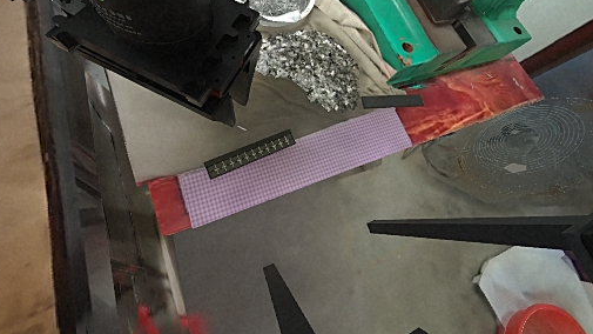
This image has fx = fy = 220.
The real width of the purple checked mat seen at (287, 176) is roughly 4.7 centimetres.
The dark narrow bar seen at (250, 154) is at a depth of 22.9 centimetres.
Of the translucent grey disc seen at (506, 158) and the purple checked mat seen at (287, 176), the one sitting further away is the translucent grey disc.
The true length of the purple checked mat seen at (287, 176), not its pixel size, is 26.2 centimetres.
